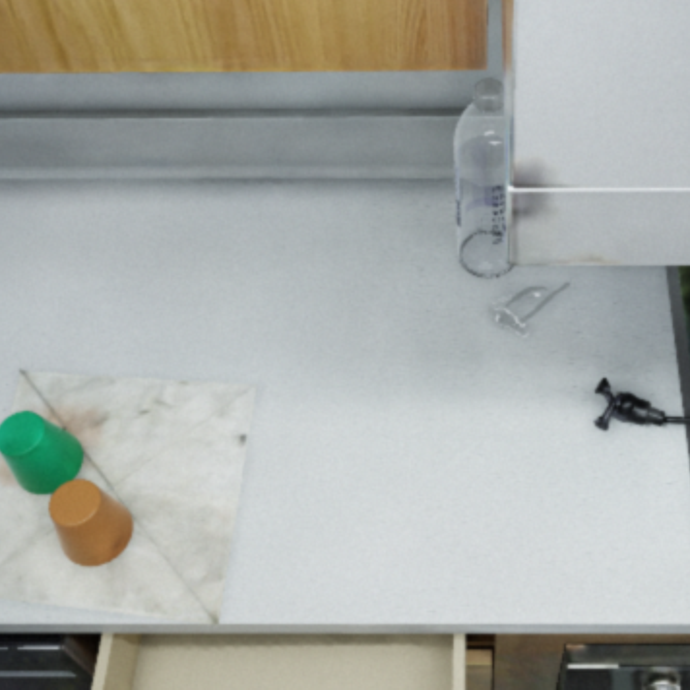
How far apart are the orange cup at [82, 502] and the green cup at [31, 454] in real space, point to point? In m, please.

0.088 m

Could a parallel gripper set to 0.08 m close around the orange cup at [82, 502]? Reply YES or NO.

NO

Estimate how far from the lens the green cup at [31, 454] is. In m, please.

1.150 m

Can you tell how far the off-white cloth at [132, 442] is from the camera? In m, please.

1.241 m

